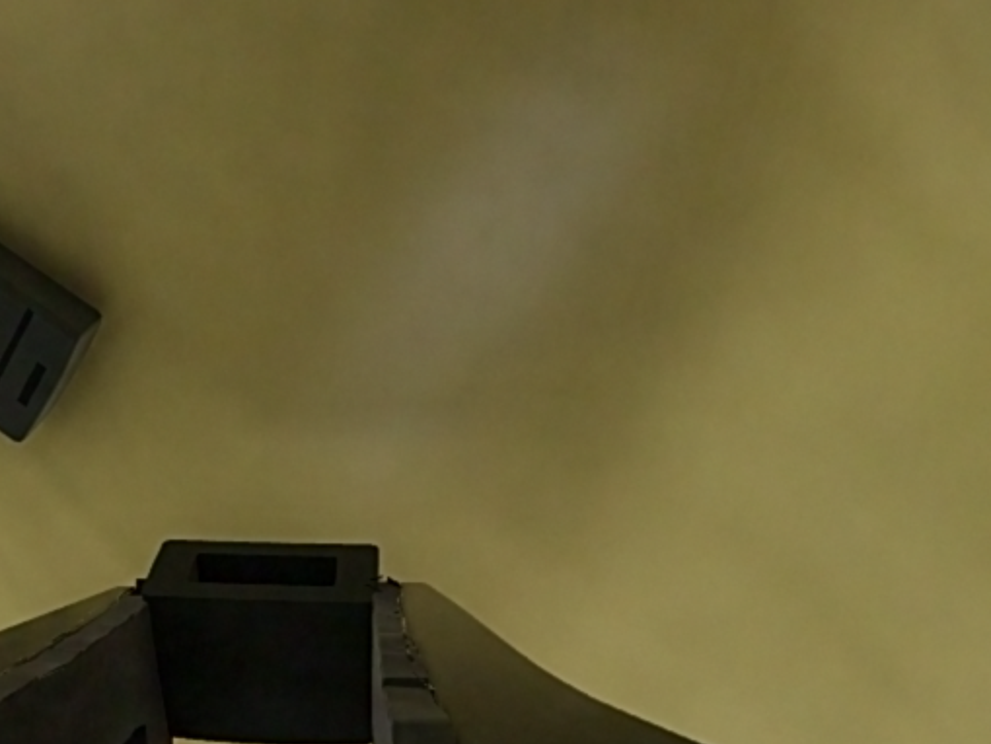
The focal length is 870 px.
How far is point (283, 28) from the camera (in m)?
0.088
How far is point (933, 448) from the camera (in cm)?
10.2
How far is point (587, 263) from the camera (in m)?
0.096
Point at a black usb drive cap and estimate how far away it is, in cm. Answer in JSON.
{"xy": [296, 663], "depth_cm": 7.0}
